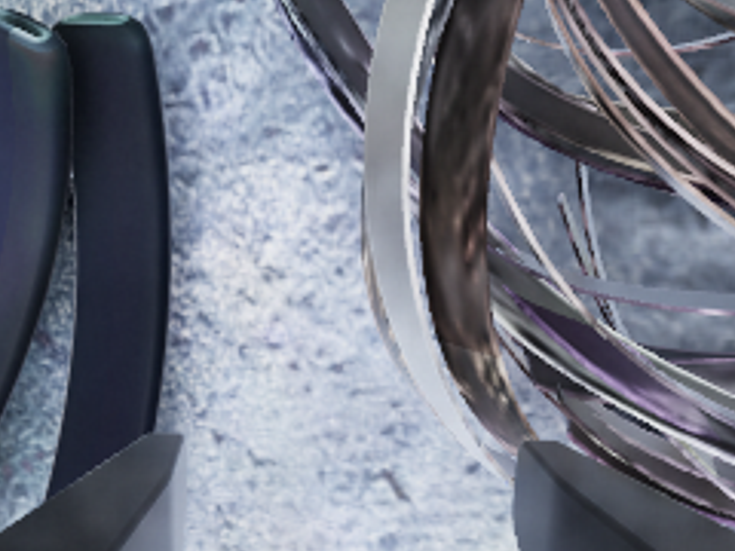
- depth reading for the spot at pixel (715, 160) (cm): 13.9
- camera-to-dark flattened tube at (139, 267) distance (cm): 23.1
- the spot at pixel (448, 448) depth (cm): 22.3
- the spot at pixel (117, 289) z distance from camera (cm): 23.4
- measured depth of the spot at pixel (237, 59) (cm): 22.6
